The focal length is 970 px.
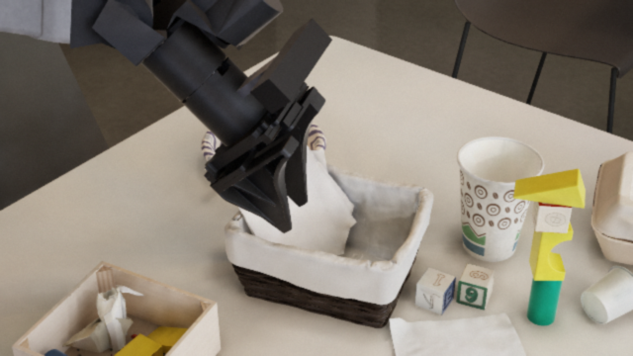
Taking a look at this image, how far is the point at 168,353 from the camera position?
0.854m

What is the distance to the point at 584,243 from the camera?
3.545 feet

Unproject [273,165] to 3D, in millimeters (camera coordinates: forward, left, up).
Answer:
(842, 37, 11)

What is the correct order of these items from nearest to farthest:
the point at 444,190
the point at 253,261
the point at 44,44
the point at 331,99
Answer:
the point at 253,261 < the point at 444,190 < the point at 331,99 < the point at 44,44

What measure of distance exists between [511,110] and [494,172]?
273 millimetres

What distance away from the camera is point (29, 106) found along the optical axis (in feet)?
5.201

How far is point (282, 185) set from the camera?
856 millimetres

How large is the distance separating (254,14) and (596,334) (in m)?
0.468

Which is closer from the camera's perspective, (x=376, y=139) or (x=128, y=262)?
(x=128, y=262)

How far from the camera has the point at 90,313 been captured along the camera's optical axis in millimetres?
956

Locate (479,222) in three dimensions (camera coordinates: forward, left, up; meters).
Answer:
(1.022, -0.171, -0.046)

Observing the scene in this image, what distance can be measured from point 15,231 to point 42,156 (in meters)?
0.519

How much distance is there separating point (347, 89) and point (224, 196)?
0.523 metres

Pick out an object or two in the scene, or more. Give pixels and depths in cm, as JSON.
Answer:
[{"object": "patterned paper cup", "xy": [494, 195], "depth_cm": 99.1}, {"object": "lined basket", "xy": [366, 276], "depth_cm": 91.9}, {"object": "yellow arch block", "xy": [540, 248], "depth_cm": 91.4}, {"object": "crumpled white paper", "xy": [108, 324], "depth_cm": 91.1}, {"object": "small round container", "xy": [616, 291], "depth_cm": 95.7}]

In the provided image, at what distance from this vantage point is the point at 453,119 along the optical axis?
51.04 inches

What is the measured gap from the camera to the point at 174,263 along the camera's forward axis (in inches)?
41.38

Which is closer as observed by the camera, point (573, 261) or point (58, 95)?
point (573, 261)

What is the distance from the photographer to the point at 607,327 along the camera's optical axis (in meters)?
0.971
